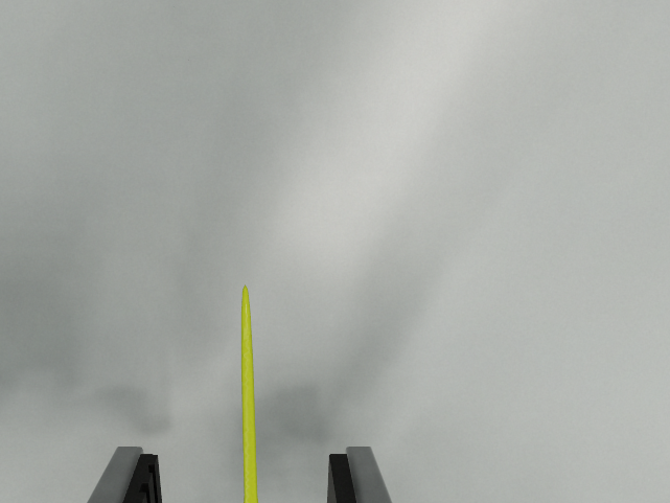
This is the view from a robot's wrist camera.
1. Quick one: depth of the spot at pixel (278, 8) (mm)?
86
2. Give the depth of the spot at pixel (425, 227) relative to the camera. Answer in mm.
101
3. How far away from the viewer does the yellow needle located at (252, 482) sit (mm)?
113
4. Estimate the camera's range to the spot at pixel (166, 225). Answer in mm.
95
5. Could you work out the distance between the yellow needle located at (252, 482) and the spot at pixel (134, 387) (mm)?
35
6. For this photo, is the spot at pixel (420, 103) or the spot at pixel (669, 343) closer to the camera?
spot at pixel (420, 103)
